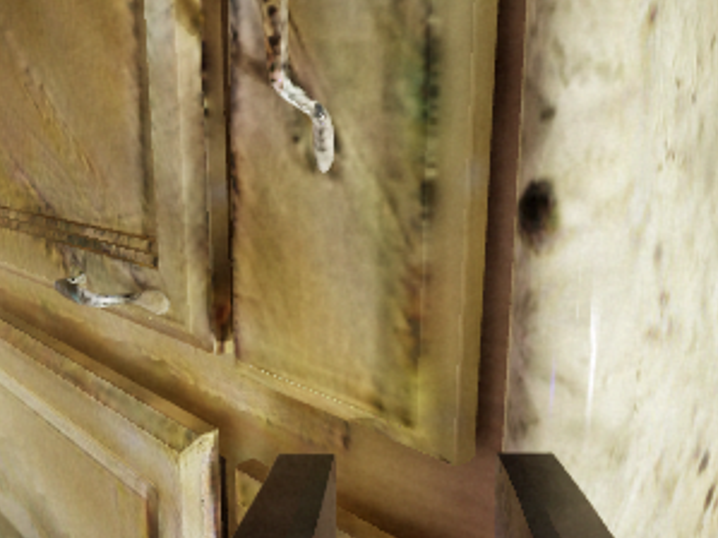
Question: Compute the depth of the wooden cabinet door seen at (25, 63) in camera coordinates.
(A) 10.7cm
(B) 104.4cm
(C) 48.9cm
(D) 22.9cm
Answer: C

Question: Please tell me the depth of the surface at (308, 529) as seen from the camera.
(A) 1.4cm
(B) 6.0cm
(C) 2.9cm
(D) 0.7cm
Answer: B

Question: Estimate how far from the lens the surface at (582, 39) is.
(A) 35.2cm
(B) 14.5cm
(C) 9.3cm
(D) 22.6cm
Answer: B

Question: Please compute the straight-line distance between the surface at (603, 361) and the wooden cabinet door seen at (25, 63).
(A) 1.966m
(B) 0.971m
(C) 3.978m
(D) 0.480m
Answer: D

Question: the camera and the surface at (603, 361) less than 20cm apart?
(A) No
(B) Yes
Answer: B

